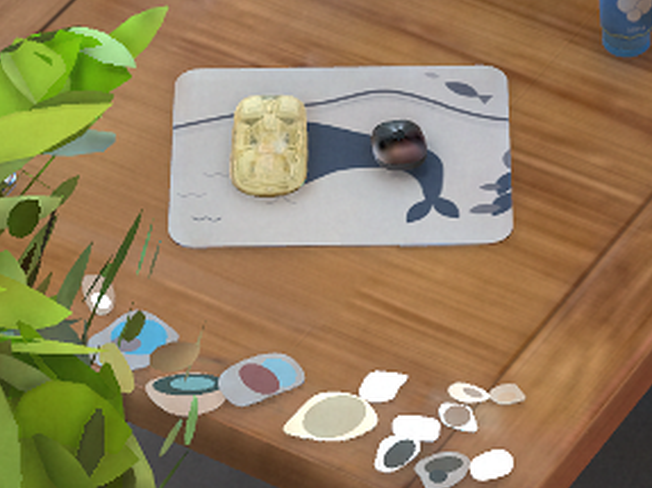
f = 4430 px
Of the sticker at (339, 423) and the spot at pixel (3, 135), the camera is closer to the spot at pixel (3, 135).
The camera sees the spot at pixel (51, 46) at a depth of 2.7m.
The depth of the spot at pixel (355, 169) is 3.5m.
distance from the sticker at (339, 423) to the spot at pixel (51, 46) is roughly 0.6m
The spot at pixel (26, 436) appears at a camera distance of 2.5m.
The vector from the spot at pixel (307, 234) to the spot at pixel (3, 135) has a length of 0.8m.
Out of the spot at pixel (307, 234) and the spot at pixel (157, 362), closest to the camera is the spot at pixel (157, 362).
